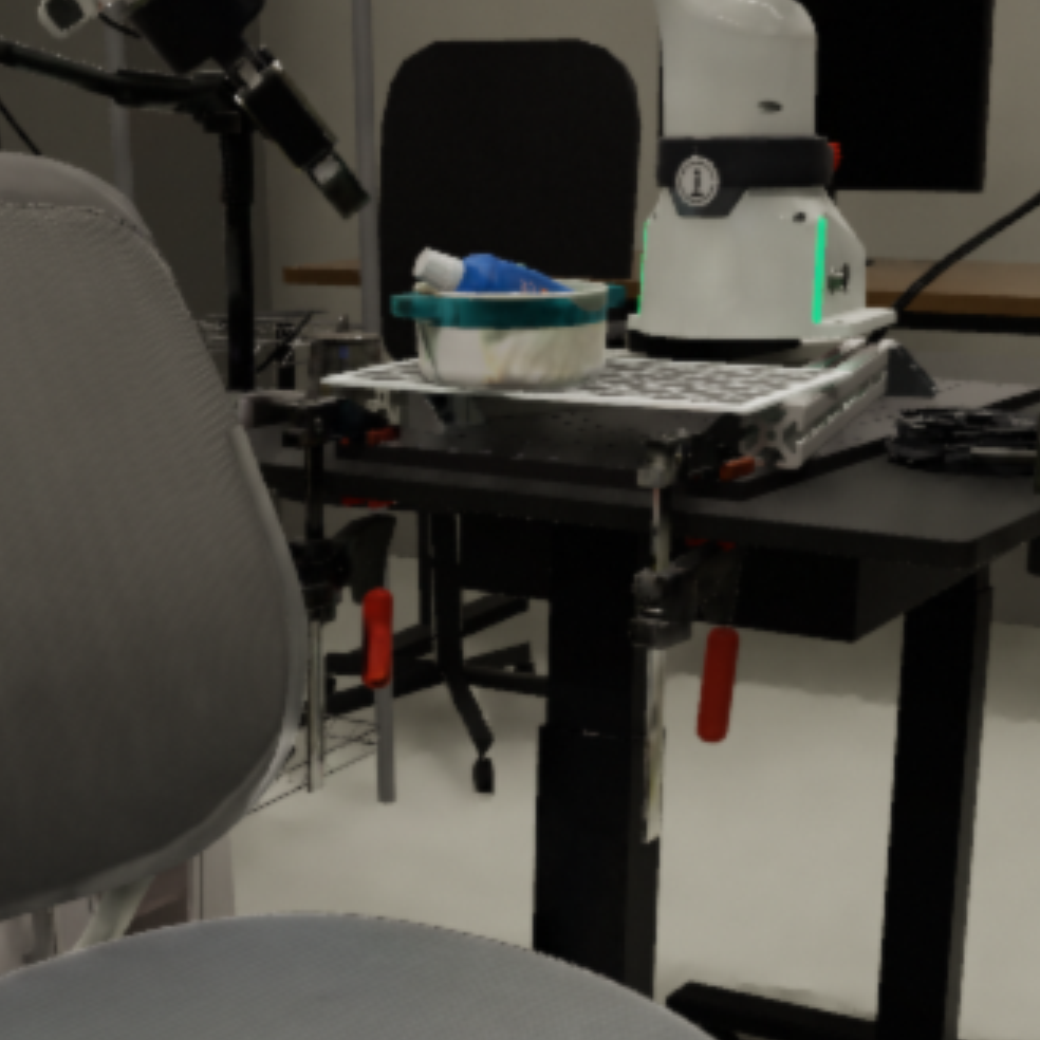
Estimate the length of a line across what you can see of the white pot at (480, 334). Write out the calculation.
Real span ≈ 11.8 cm
Opposite edges: (419, 334), (604, 334)
Span in the image = 604 - 419 = 185 px
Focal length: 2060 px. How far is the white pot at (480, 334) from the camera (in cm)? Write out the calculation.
Depth = focal length × real span / span in the image = 2060 × 11.8 / 185 = 131.4 cm
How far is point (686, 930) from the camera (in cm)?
263.9
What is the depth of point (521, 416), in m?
1.514
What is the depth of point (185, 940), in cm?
119.7
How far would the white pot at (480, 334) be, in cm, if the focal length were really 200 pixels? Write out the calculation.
Depth = focal length × real span / span in the image = 200 × 11.8 / 185 = 12.8 cm
